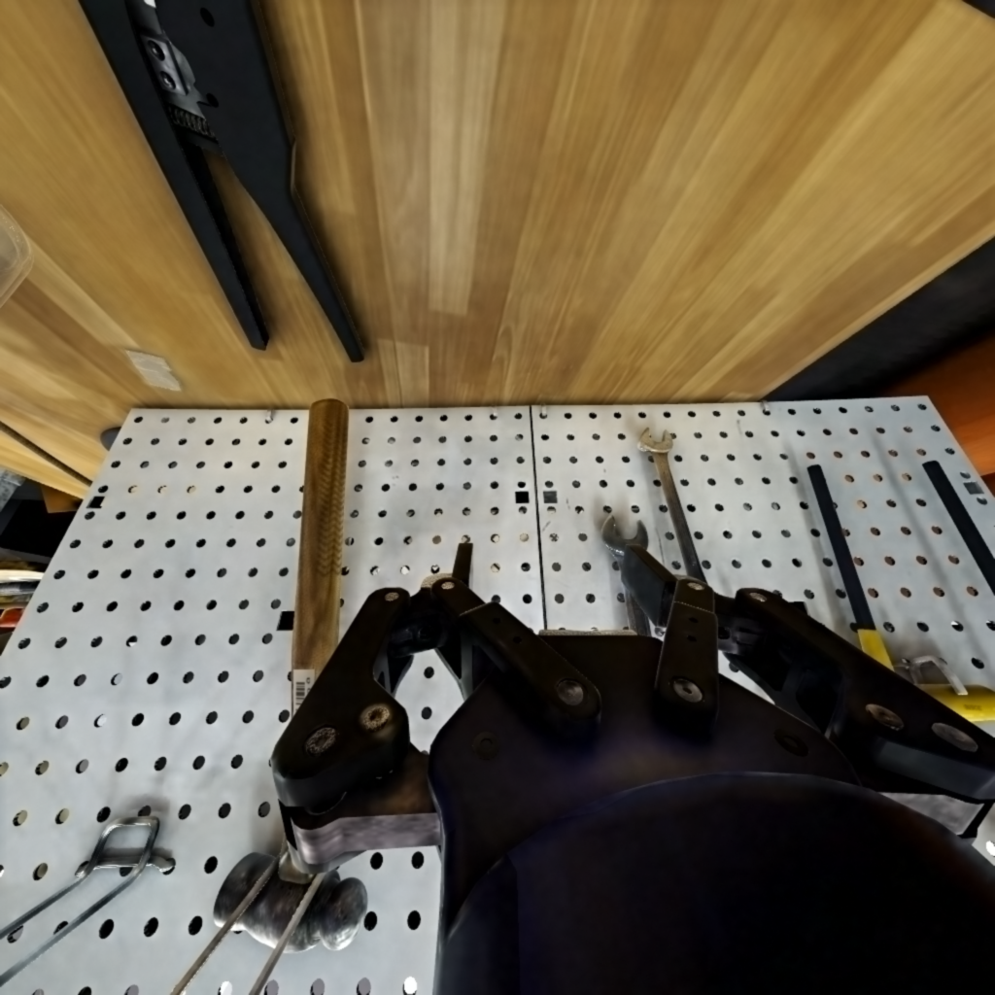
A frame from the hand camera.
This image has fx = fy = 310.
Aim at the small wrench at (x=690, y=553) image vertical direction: down
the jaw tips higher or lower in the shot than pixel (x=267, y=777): higher
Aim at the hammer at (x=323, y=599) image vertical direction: down
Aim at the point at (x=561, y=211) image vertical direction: up
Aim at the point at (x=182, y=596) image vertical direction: down
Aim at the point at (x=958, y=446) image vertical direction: up
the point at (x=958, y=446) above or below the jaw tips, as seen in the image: above
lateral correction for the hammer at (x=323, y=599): left
